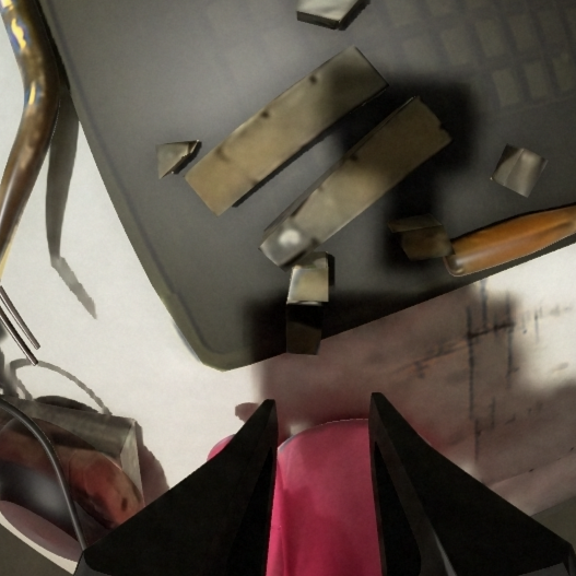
**Tell me which of the dark maroon rounded container @ x=62, y=455 and the surface at x=273, y=104 sits nearer to the lens. Reply in plain English.**
The surface at x=273, y=104 is in front.

**how far away is the block @ x=310, y=325 from the camera in this shot
Measure in cm. Reply in plain English.**
I'd say 14.0 cm.

**Depth reading at the brown handled screwdriver @ x=494, y=238 in cm? Reply in plain English.**
Roughly 11.8 cm.

**what depth is the bent metal rod @ x=35, y=45 at
Measure in cm. Reply in plain English.**
Close to 9.8 cm.

**Give the depth of the surface at x=153, y=113 relative to the camera. Measure in cm. Reply in plain English.**
It's 11.9 cm away.

**How far off is the surface at x=118, y=567 from whoever took this picture in cm? Reply in plain English.**
Roughly 4.0 cm.

**I'm trying to tell which is farther from the camera, the surface at x=496, y=178 or the surface at x=208, y=494. Reply in plain English.**
That's the surface at x=496, y=178.

**Tell me if the surface at x=261, y=51 is farther away than the surface at x=44, y=533. (Y/N)**
N

